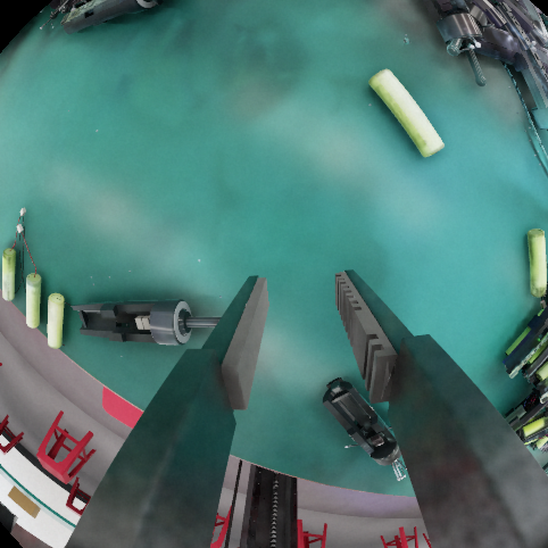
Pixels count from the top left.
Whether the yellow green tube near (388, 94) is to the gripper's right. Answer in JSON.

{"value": true}

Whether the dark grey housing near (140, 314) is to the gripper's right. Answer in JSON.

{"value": false}

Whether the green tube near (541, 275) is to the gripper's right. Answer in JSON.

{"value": true}

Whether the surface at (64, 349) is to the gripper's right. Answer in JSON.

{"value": false}

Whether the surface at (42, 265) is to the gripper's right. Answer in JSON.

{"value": false}

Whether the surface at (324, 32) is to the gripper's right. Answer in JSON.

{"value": true}

